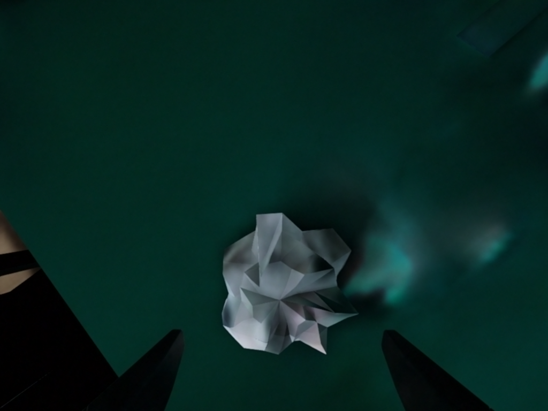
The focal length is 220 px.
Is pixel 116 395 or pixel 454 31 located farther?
pixel 454 31

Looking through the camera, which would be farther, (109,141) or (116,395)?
(109,141)

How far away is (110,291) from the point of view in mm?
156

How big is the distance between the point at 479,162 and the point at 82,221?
0.936 ft

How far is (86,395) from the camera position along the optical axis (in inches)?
28.90

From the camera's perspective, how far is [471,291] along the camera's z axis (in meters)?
0.15

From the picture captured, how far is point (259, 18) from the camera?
0.16 meters

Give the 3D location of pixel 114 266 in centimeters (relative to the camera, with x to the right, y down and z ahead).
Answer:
(-11.3, 4.4, 15.6)

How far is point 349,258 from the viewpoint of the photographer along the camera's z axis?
0.15 meters

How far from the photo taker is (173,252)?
156 millimetres

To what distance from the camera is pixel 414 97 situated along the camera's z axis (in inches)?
6.16

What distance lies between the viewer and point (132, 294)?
156 mm

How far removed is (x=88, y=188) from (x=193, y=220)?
0.259ft

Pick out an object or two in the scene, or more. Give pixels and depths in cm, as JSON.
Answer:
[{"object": "crumpled paper", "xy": [270, 287], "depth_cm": 11.2}]

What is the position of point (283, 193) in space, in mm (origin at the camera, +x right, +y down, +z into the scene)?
(7, -9, 156)

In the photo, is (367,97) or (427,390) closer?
(427,390)

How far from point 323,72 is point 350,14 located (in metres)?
0.05

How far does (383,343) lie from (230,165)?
13.3 centimetres
